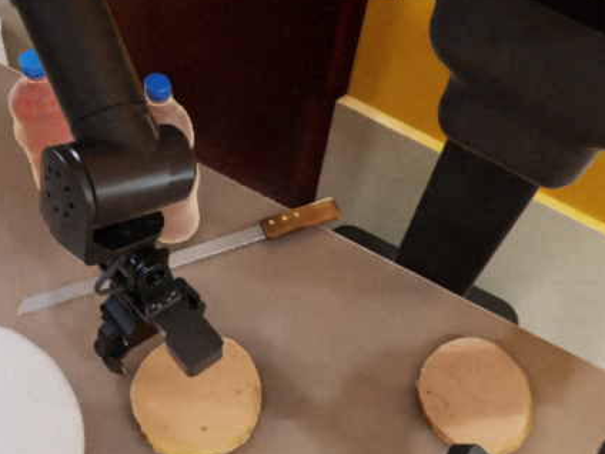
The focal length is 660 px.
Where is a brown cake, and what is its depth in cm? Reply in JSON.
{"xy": [460, 399], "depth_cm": 89.4}
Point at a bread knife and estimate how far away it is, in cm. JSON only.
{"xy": [304, 220], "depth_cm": 99.0}
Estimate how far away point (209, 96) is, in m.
1.859
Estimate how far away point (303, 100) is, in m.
1.707
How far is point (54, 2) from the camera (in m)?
0.563
